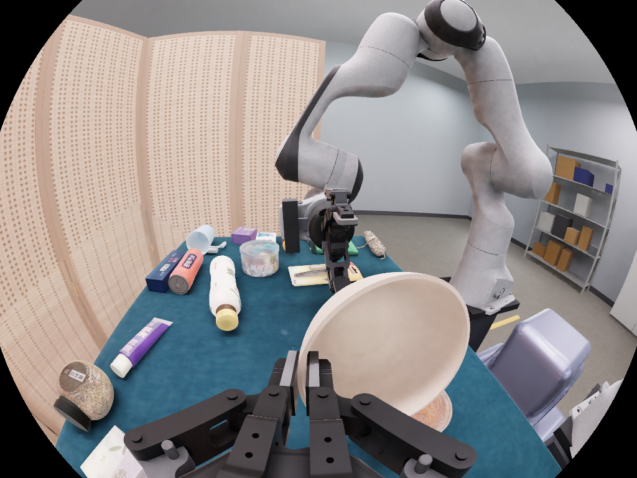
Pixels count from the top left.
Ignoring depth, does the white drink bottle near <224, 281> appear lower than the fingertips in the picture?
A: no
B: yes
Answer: A
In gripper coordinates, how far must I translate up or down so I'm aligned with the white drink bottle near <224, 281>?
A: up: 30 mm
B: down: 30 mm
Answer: B
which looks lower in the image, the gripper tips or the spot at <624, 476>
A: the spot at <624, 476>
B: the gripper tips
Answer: A
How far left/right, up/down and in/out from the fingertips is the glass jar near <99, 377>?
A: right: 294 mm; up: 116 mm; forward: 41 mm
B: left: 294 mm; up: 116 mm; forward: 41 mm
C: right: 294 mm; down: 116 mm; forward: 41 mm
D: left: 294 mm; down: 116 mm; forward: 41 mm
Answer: D
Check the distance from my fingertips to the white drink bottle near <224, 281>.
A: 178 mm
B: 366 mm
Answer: B
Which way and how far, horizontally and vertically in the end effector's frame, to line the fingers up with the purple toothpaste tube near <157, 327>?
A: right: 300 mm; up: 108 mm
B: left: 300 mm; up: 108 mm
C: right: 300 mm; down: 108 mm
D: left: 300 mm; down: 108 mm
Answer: D
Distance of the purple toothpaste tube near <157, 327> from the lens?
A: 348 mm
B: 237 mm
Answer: A
